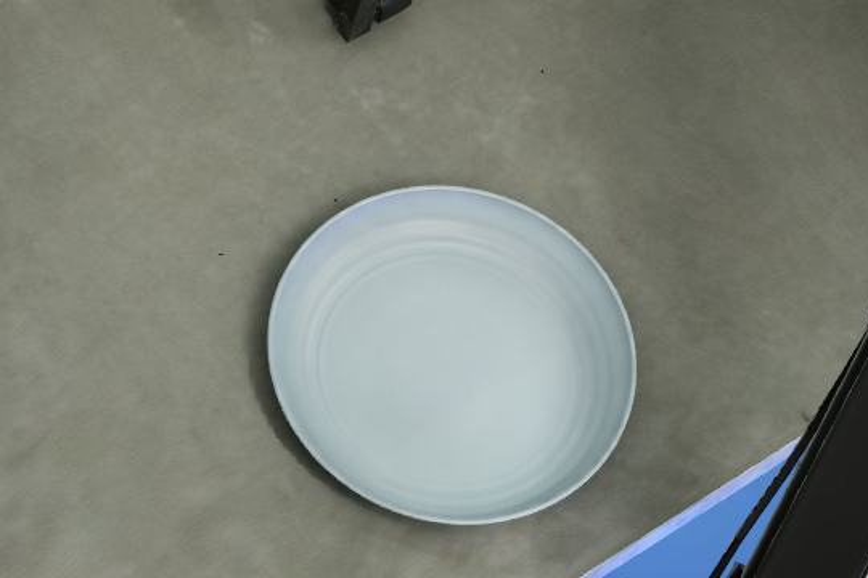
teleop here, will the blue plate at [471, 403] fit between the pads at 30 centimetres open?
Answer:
yes
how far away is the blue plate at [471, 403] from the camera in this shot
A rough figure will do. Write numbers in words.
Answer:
one hundred ninety-seven centimetres
